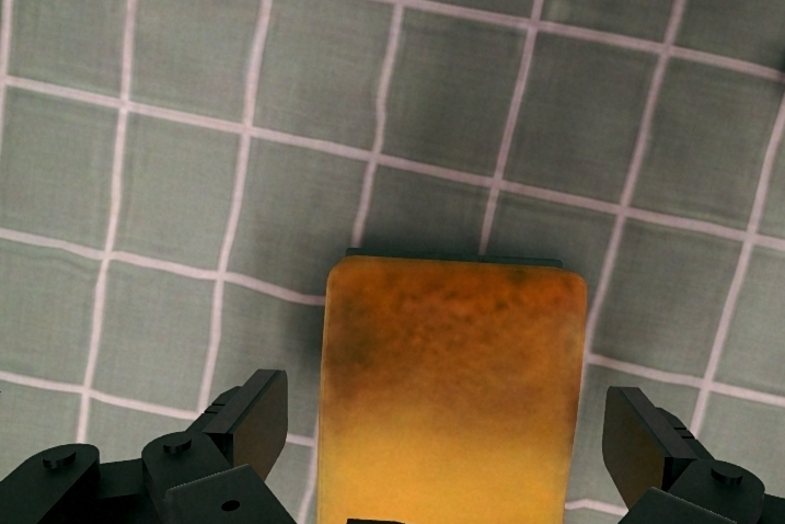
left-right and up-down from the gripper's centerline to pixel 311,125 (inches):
1.6 left, then 3.0 up
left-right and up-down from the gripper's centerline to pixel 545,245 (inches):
1.2 right, then 1.6 up
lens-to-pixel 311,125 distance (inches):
6.4
